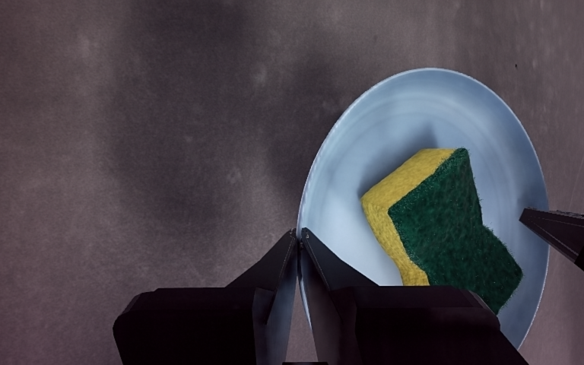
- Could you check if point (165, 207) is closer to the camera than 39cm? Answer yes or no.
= yes
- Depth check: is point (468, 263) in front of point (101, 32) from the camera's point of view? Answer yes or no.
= yes
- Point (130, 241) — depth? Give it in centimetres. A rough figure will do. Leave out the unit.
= 19
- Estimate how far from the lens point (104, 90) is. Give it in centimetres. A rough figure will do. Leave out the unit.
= 18
